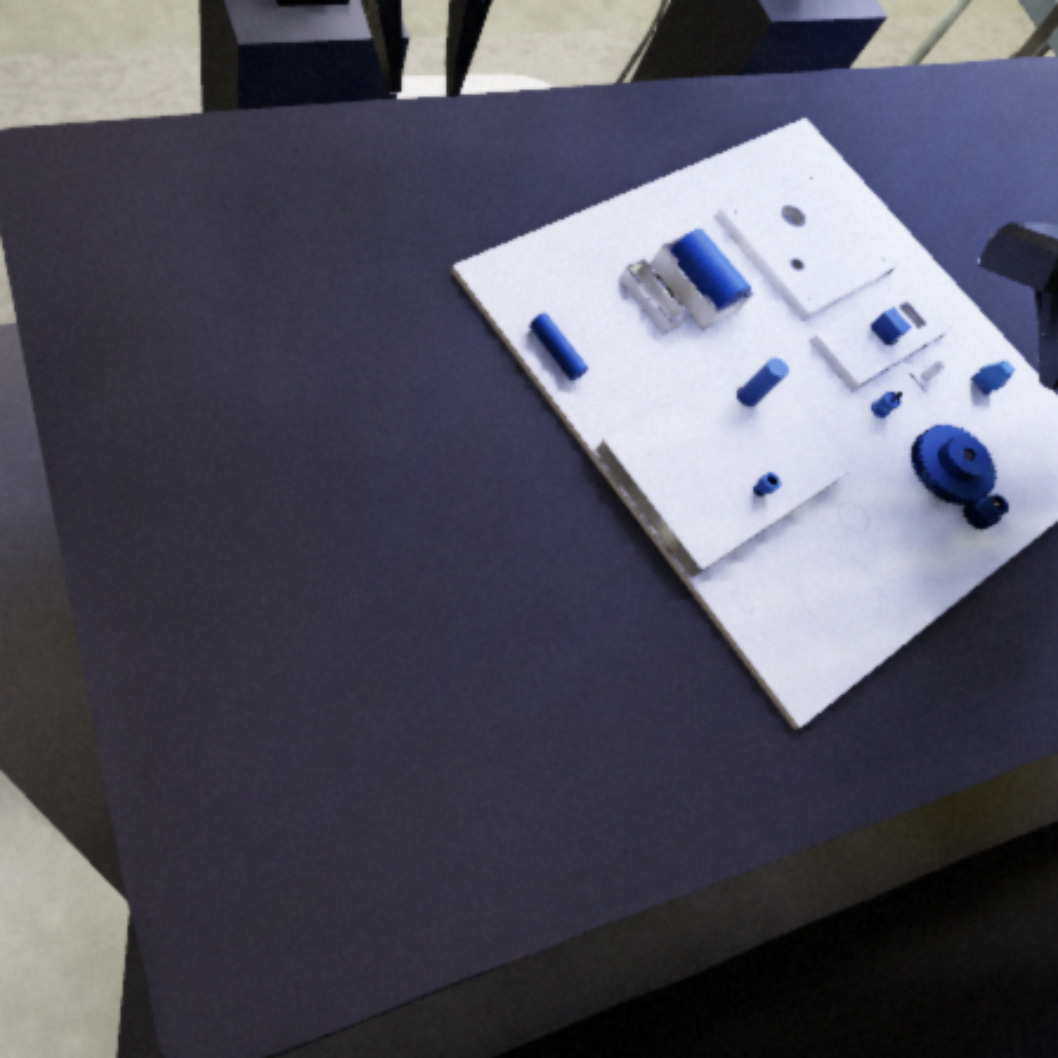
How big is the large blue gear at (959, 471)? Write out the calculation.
Physical size: about 6.1 cm
Endpoints: (921, 433), (983, 495)
Apparent size = sqrt((983 - 921)^2 + (495 - 433)^2) = 88 px
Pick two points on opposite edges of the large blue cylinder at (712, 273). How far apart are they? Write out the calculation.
Physical size: about 5.9 cm
Endpoints: (682, 238), (734, 299)
Apparent size = sqrt((734 - 682)^2 + (299 - 238)^2) = 80 px
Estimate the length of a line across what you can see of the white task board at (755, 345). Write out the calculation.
Physical size: about 38.1 cm
Endpoints: (632, 191), (958, 599)
Apparent size = sqrt((958 - 632)^2 + (599 - 191)^2) = 522 px
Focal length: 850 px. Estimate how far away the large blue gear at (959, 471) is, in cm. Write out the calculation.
Distance = focal length * physical size / apparent size = 850 * 6.1 / 88 = 58.9 cm
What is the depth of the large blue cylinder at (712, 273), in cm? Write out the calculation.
Distance = focal length * physical size / apparent size = 850 * 5.9 / 80 = 62.7 cm
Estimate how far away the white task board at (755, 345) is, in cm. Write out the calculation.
Distance = focal length * physical size / apparent size = 850 * 38.1 / 522 = 62.0 cm
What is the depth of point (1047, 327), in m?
0.565
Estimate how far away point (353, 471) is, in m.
0.535
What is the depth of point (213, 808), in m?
0.447
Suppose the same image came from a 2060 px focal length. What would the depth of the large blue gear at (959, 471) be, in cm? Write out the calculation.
Distance = focal length * physical size / apparent size = 2060 * 6.1 / 88 = 142.8 cm
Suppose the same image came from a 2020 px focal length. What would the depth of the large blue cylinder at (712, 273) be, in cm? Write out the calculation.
Distance = focal length * physical size / apparent size = 2020 * 5.9 / 80 = 149.0 cm
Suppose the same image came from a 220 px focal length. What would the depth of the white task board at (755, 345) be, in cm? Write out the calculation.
Distance = focal length * physical size / apparent size = 220 * 38.1 / 522 = 16.1 cm
